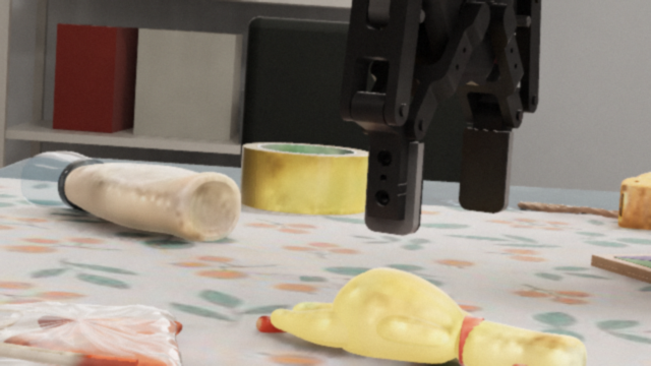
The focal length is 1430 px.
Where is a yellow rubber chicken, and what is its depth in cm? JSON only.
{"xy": [437, 333], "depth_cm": 59.9}
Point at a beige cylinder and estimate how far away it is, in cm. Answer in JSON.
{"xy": [166, 206], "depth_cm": 88.7}
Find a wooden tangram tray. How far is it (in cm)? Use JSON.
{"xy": [641, 272], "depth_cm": 86.1}
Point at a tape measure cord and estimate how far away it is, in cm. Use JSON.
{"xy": [540, 207], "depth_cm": 117.7}
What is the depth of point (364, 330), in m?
0.609
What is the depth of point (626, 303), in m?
0.783
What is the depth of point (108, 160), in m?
1.379
